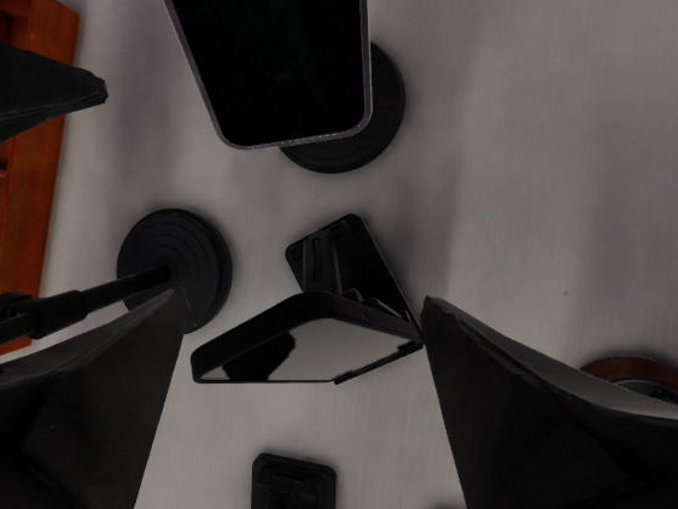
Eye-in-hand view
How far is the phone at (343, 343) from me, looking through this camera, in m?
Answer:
0.210 m
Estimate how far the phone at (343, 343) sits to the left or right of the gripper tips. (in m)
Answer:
0.022 m to the right
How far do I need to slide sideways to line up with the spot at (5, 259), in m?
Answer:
0.277 m to the left
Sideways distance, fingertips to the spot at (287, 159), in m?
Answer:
0.014 m to the left
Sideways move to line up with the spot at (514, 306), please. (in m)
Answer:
0.155 m to the right
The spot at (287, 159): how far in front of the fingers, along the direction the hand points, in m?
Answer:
0.197 m
